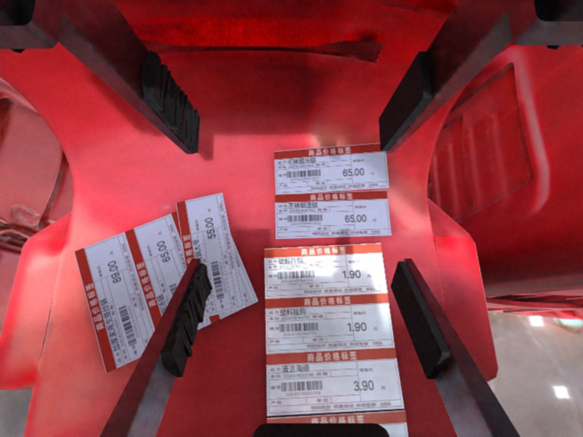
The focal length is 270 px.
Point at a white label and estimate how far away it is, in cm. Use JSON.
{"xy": [334, 219], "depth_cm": 21.8}
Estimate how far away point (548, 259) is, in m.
0.23
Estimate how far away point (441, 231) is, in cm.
22.4
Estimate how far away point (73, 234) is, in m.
0.21
